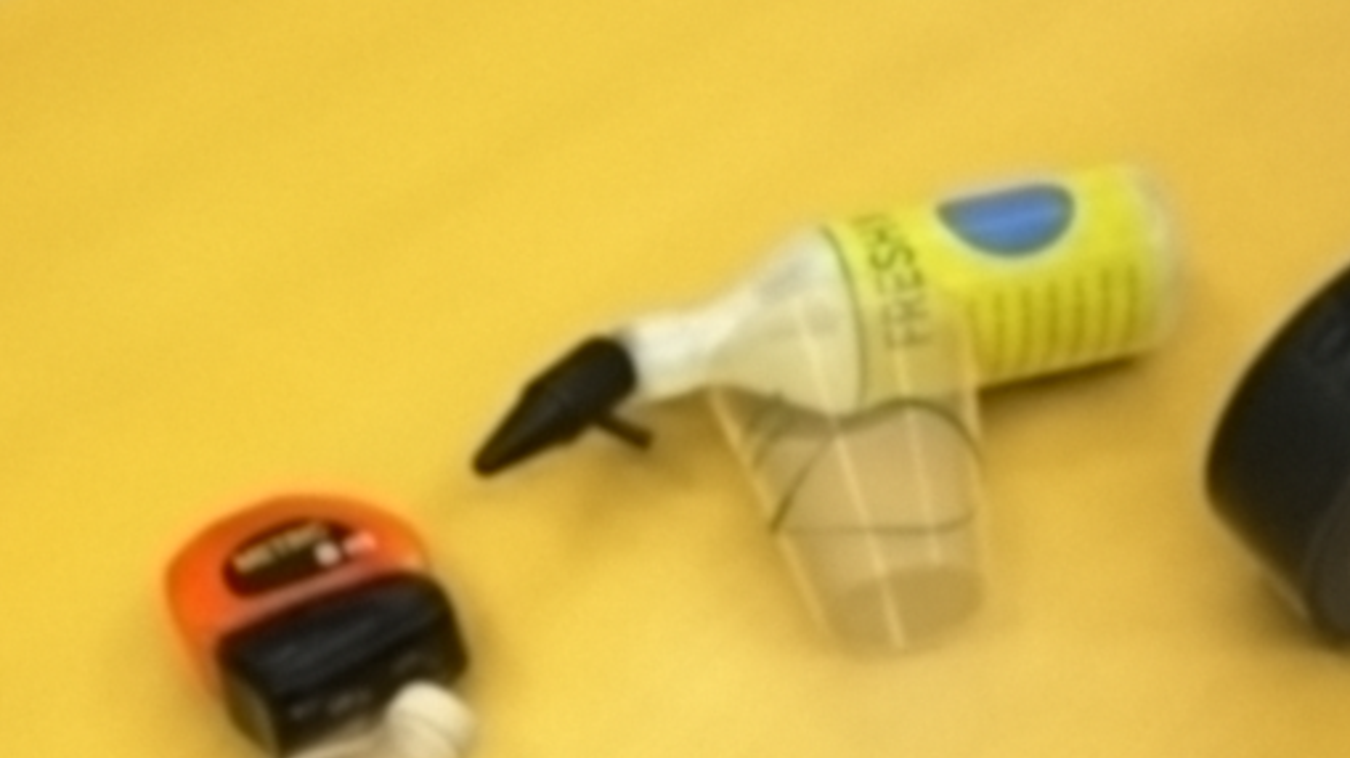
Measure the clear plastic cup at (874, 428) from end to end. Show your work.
True size ≈ 11.7 cm
Edges: (803, 283), (970, 624)
Size in pixels = sqrt((970 - 803)^2 + (624 - 283)^2) = 380 px
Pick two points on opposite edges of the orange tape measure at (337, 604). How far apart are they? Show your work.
True size ≈ 8.2 cm
Edges: (193, 677), (429, 559)
Size in pixels = sqrt((429 - 193)^2 + (677 - 559)^2) = 264 px
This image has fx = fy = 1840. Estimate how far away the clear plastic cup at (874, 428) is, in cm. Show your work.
Depth = focal length * true size / size in pixels = 1840 * 11.7 / 380 = 56.7 cm
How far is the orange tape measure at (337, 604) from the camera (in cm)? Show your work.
Depth = focal length * true size / size in pixels = 1840 * 8.2 / 264 = 57.2 cm
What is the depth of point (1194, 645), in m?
0.574
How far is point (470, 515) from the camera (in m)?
0.637
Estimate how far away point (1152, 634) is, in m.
0.578
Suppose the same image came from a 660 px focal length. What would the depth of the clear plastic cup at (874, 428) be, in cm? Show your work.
Depth = focal length * true size / size in pixels = 660 * 11.7 / 380 = 20.3 cm
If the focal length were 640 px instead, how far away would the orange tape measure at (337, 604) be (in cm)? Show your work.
Depth = focal length * true size / size in pixels = 640 * 8.2 / 264 = 19.9 cm
